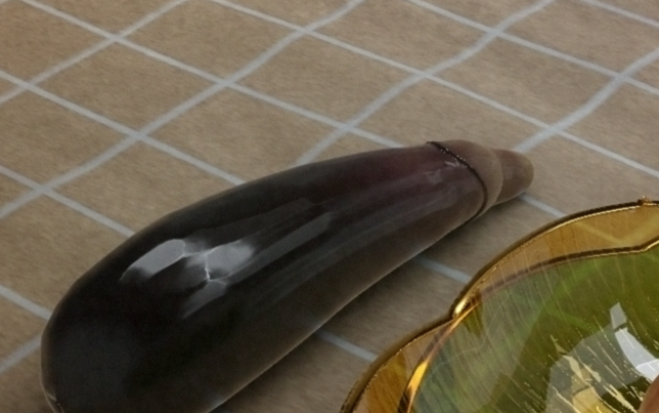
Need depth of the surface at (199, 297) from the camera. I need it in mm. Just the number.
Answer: 421
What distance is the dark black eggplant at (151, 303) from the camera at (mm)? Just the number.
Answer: 416
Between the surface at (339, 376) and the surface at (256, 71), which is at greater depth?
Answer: surface at (256, 71)
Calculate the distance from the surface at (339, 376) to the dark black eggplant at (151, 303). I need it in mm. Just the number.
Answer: 62
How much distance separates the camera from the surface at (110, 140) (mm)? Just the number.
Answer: 546
